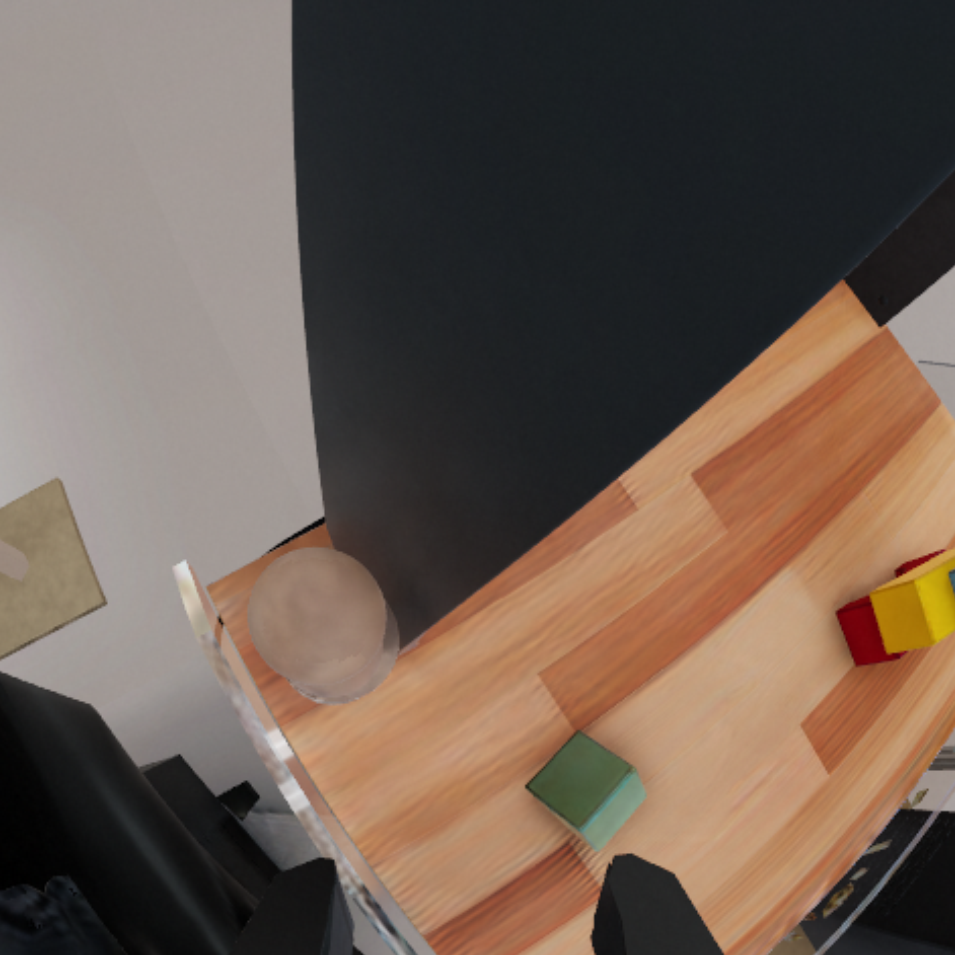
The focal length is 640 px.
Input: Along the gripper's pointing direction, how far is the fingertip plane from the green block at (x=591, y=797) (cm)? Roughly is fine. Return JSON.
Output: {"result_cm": 8}
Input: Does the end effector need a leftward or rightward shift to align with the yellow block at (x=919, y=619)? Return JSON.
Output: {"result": "right"}
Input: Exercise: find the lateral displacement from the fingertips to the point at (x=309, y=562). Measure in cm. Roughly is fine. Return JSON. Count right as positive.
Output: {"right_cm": -2}
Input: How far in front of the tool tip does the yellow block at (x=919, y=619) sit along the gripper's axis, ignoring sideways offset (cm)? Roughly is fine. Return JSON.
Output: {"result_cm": 10}
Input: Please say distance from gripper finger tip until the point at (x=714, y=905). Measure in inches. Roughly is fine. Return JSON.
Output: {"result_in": 7}
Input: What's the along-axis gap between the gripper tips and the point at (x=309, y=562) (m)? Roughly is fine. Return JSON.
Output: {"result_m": 0.01}
